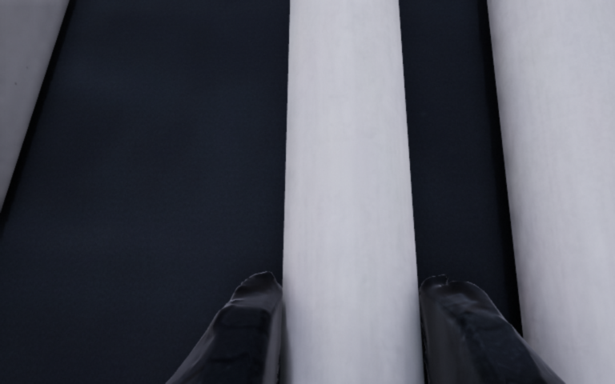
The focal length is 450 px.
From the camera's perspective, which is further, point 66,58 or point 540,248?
point 66,58

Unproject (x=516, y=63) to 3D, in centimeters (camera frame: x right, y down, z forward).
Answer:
(5.9, -3.6, 12.5)

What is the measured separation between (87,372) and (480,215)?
0.401ft

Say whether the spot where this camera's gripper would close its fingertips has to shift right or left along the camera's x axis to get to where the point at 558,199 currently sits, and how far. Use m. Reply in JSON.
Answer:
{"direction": "right", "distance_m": 0.049}

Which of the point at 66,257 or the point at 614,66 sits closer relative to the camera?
the point at 614,66

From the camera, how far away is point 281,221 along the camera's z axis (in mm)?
140

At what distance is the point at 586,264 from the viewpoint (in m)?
0.096

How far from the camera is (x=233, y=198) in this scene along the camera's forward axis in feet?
0.473

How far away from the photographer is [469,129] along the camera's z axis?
0.488 feet

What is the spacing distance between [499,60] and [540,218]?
0.054 meters

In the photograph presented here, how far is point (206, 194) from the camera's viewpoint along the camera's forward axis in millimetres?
145

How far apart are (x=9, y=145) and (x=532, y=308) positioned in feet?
0.538

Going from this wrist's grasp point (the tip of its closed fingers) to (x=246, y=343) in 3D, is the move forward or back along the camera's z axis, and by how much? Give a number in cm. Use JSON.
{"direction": "back", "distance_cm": 4.0}

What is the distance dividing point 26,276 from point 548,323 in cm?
14.5

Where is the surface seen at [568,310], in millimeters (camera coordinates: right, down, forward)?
(56, 25, 95)

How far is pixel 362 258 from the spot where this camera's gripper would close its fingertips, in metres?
0.021

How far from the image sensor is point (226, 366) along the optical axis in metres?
0.063

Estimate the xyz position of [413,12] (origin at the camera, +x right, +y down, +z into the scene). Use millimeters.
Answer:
(41, -70, 173)

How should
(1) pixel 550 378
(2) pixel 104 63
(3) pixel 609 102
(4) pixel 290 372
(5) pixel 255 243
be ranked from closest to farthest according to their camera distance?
1. (1) pixel 550 378
2. (4) pixel 290 372
3. (3) pixel 609 102
4. (5) pixel 255 243
5. (2) pixel 104 63

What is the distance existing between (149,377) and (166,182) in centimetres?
6.0

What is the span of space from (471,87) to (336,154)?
0.081 m

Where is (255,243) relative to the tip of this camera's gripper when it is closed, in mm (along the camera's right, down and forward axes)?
(-25, -9, 30)

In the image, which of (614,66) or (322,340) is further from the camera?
(614,66)

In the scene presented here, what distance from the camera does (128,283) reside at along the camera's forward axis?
13.4 cm

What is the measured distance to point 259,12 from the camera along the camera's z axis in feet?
0.586

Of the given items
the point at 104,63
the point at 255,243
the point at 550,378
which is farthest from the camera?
the point at 104,63

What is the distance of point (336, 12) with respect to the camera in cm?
11.7
